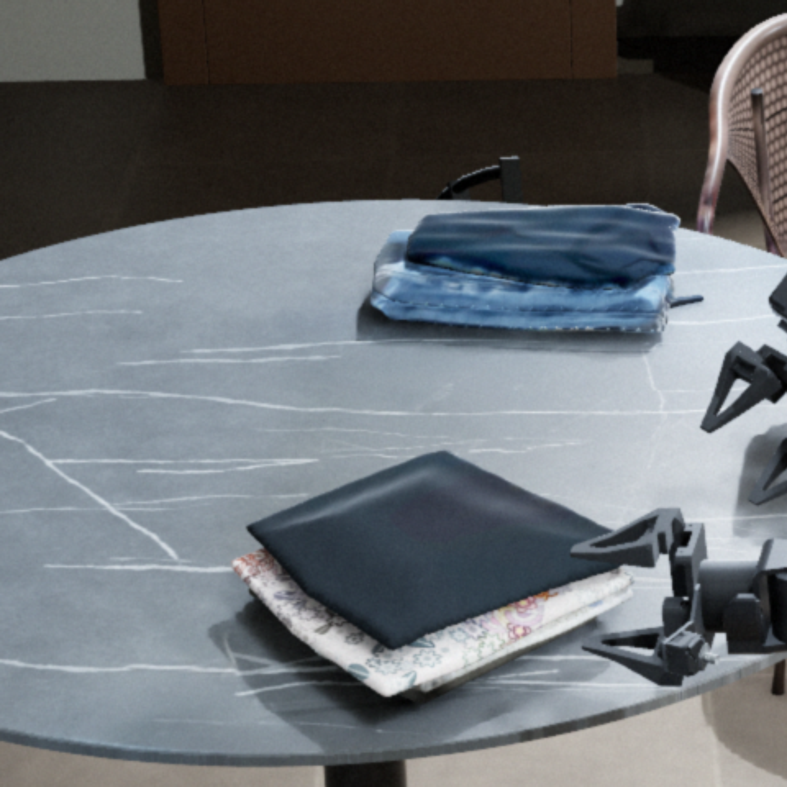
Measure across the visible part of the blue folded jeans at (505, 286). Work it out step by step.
Physical size ≈ 32.8 cm
Edge pixels: (374, 271), (663, 306)
Apparent size = sqrt((663 - 374)^2 + (306 - 271)^2) = 291 px
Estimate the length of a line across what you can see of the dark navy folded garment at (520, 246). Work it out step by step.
Physical size ≈ 30.3 cm
Edge pixels: (406, 246), (677, 246)
Apparent size = 677 - 406 = 271 px
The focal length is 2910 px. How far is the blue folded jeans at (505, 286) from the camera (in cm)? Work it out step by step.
Depth = focal length * physical size / apparent size = 2910 * 32.8 / 291 = 328.0 cm
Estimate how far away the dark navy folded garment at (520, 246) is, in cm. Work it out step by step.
Depth = focal length * physical size / apparent size = 2910 * 30.3 / 271 = 325.4 cm
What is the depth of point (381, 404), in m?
3.045
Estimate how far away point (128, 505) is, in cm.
284.0
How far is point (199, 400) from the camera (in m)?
3.060
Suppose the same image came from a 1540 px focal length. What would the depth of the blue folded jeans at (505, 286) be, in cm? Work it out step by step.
Depth = focal length * physical size / apparent size = 1540 * 32.8 / 291 = 173.6 cm
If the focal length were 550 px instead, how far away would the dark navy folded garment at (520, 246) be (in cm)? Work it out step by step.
Depth = focal length * physical size / apparent size = 550 * 30.3 / 271 = 61.5 cm
